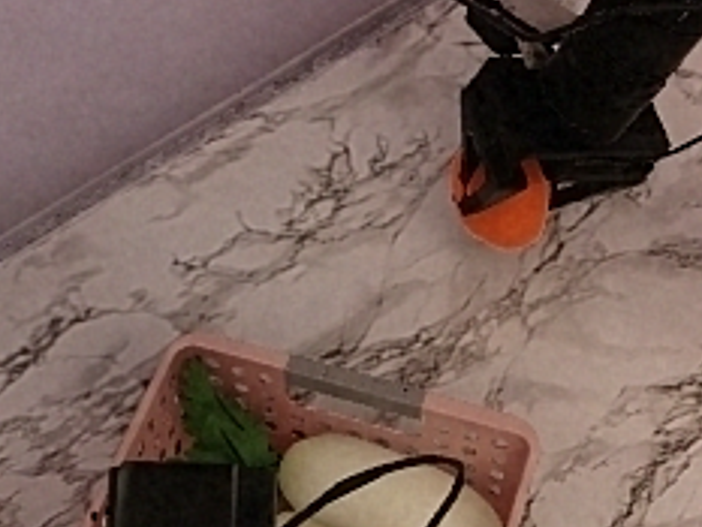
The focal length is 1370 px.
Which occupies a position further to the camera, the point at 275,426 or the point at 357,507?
the point at 275,426

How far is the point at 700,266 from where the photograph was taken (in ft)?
2.88

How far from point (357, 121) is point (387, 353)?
19.2 cm

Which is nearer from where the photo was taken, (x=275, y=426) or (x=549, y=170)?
(x=549, y=170)

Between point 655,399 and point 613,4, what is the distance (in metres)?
0.25

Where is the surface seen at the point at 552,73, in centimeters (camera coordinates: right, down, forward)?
(10.8, -10.1, 74.0)

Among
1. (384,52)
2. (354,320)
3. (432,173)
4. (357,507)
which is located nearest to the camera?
(357,507)

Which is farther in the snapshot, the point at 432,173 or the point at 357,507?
the point at 432,173

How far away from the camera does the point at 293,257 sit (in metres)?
0.89

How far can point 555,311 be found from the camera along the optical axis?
0.86 m

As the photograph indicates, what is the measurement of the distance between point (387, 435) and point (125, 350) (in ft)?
0.62

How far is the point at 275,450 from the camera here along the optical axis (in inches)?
31.15

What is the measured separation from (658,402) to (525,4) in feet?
0.81

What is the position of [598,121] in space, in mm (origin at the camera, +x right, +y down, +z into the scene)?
(132, -75, 736)

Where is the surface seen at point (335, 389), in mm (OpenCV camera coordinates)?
(-8, 68, 732)

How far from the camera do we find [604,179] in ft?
2.56

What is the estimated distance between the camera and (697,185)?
0.92m

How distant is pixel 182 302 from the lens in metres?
0.86

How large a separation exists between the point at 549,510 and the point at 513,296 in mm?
150

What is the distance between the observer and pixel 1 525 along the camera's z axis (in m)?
0.77

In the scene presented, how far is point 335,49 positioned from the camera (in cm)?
101.7

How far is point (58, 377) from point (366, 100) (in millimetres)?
295

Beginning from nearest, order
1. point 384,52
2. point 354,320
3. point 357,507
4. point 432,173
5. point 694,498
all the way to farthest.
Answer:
point 357,507
point 694,498
point 354,320
point 432,173
point 384,52
